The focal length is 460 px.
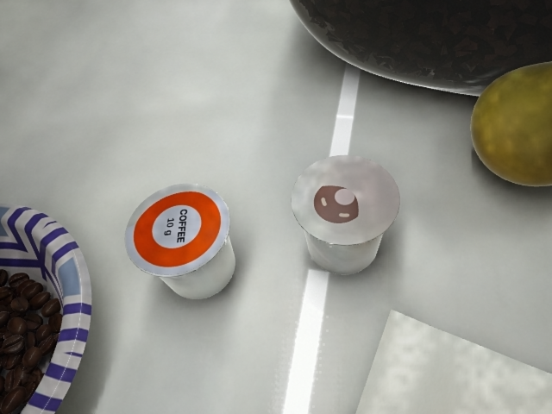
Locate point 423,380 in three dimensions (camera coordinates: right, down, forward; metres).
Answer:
(0.066, 0.078, 0.206)

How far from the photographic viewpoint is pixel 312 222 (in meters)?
0.206

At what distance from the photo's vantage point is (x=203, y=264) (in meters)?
0.202

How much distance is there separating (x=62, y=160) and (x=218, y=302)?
15.5 centimetres

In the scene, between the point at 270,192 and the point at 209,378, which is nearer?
the point at 209,378

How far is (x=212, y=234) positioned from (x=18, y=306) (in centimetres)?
11.5

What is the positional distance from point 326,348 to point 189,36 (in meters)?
0.269

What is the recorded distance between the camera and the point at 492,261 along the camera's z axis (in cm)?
23.6

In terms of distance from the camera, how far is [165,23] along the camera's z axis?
0.381 m

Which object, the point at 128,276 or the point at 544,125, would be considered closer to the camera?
the point at 544,125

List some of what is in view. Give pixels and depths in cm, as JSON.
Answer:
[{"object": "creamer cup", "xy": [333, 190], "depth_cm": 21.4}, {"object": "coffee bean", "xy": [15, 327], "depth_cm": 23.1}]

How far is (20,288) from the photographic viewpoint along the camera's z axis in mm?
248

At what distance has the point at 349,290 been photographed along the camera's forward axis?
9.28 inches

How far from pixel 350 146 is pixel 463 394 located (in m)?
0.153

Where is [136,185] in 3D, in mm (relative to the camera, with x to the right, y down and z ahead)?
(-88, -14, 289)

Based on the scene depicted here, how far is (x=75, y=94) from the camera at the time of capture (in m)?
0.344

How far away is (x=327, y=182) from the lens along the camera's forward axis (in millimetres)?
217

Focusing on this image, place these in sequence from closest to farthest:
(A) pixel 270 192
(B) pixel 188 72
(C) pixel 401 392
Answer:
(C) pixel 401 392 < (A) pixel 270 192 < (B) pixel 188 72
